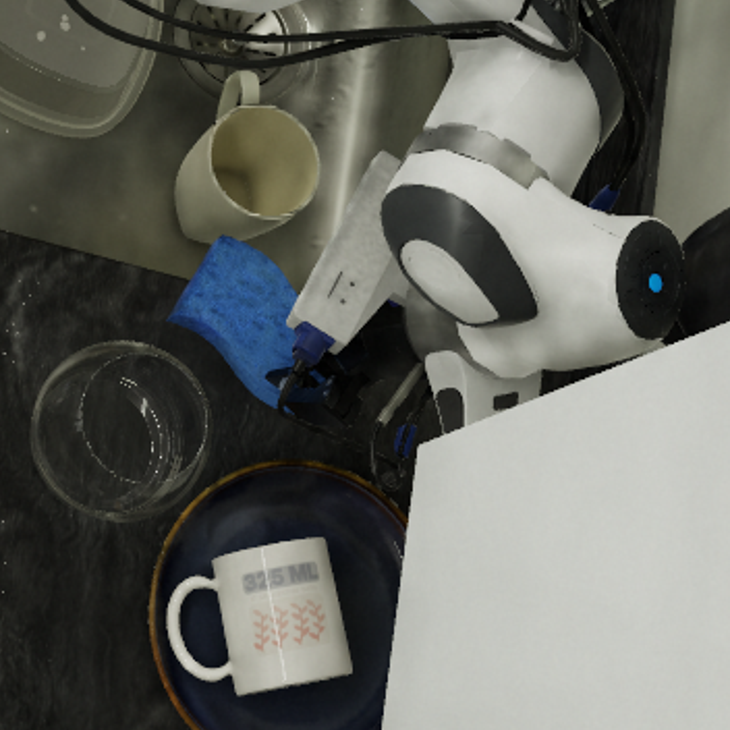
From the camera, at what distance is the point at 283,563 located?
1.561m

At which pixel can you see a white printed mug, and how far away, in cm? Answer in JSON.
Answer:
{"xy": [266, 604], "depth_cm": 155.6}

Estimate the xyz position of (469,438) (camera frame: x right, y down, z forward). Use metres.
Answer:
(0.052, 0.036, 1.152)

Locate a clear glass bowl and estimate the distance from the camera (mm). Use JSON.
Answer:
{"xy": [119, 448], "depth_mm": 1620}

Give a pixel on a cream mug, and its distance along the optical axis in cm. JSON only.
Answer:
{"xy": [272, 175], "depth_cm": 183.8}

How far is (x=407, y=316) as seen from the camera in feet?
4.764

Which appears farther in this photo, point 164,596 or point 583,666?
point 164,596

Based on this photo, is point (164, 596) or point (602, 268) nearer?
point (602, 268)

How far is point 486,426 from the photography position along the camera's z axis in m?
1.138

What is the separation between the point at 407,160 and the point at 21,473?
1.327 ft

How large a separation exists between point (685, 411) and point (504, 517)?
0.155 m

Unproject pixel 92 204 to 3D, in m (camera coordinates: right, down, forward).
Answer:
(-0.213, -0.125, 1.815)

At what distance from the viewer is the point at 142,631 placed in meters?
1.604

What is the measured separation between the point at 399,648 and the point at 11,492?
493mm

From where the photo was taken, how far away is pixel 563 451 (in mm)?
1057

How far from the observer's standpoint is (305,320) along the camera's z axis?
1.411 metres

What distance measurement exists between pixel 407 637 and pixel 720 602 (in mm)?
286

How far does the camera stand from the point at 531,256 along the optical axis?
1.328 metres

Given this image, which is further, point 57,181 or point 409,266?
point 57,181

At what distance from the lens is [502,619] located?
3.517 feet
